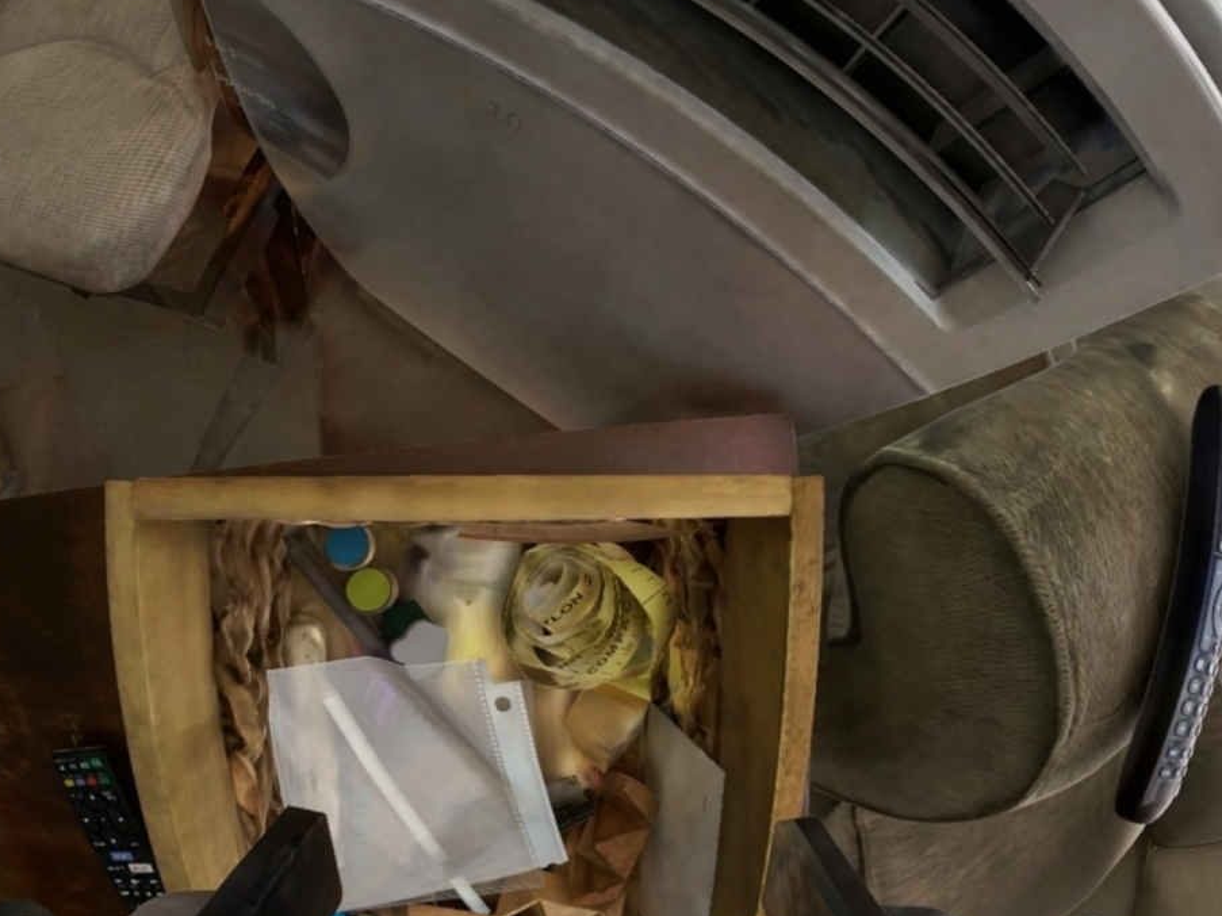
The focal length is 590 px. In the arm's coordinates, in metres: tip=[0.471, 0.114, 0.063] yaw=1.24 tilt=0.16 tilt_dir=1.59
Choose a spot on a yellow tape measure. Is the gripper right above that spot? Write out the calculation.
Yellow tape measure: at (606, 606)
Going straight down, the gripper lands at: (513, 650)
Offset right in the picture ≈ 0.034 m
Offset up in the picture ≈ 0.022 m
Picture right, in the arm's axes = (cos(yaw), sin(yaw)) = (cos(1.24), sin(1.24)) = (0.325, 0.946)
Picture up, in the arm's axes = (-sin(yaw), cos(yaw)) = (-0.946, 0.325)
Move = offset right * picture right + offset up * picture up = 0.034 * (0.325, 0.946) + 0.022 * (-0.946, 0.325) = (-0.010, 0.039) m
Target = tip + move = (0.471, 0.114) + (-0.010, 0.039) = (0.461, 0.153) m
Length of the move = sqrt((-0.010)^2 + 0.039^2) = 0.040 m
Lined up (within 0.02 m)? 0.040 >= 0.02, so no
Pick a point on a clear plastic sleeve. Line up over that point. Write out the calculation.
Clear plastic sleeve: at (403, 766)
Going straight down, the gripper lands at: (513, 650)
Offset right in the picture ≈ -0.046 m
Offset up in the picture ≈ -0.048 m
Picture right, in the arm's axes = (cos(yaw), sin(yaw)) = (cos(1.24), sin(1.24)) = (0.325, 0.946)
Picture up, in the arm's axes = (-sin(yaw), cos(yaw)) = (-0.946, 0.325)
Move = offset right * picture right + offset up * picture up = -0.046 * (0.325, 0.946) + (-0.048) * (-0.946, 0.325) = (0.030, -0.059) m
Target = tip + move = (0.471, 0.114) + (0.030, -0.059) = (0.501, 0.055) m
Length of the move = sqrt(0.030^2 + (-0.059)^2) = 0.066 m
Lined up to begin with (within 0.02 m)? 0.066 >= 0.02, so no
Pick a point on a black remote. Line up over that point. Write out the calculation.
Black remote: at (1186, 662)
Going straight down, the gripper lands at: (513, 650)
Offset right in the picture ≈ 0.268 m
Offset up in the picture ≈ -0.011 m
Picture right, in the arm's axes = (cos(yaw), sin(yaw)) = (cos(1.24), sin(1.24)) = (0.325, 0.946)
Picture up, in the arm's axes = (-sin(yaw), cos(yaw)) = (-0.946, 0.325)
Move = offset right * picture right + offset up * picture up = 0.268 * (0.325, 0.946) + (-0.011) * (-0.946, 0.325) = (0.098, 0.250) m
Target = tip + move = (0.471, 0.114) + (0.098, 0.250) = (0.569, 0.364) m
Length of the move = sqrt(0.098^2 + 0.250^2) = 0.269 m
Lined up to begin with (within 0.02 m)? 0.269 >= 0.02, so no
